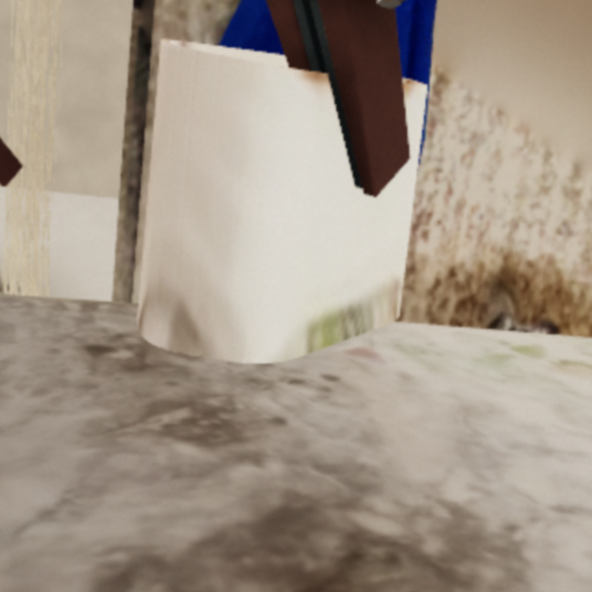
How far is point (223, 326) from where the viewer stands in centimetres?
23.4

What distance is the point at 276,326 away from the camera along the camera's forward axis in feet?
0.777

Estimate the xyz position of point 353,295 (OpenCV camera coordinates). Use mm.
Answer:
(19, 0, 262)

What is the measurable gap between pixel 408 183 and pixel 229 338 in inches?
3.21

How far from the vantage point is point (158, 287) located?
237 mm

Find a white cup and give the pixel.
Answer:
[223, 207]

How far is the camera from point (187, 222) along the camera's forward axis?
0.227m

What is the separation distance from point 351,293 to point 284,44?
7.8cm

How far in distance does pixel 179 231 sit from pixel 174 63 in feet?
0.140

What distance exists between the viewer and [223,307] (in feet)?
0.762

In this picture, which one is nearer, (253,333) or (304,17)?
(304,17)

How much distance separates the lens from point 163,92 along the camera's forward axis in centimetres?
22.5

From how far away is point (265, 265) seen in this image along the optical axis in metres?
0.229

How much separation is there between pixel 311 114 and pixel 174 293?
0.200ft

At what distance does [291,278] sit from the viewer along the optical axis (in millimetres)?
234

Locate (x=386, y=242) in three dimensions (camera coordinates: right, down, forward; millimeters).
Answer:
(30, -17, 269)
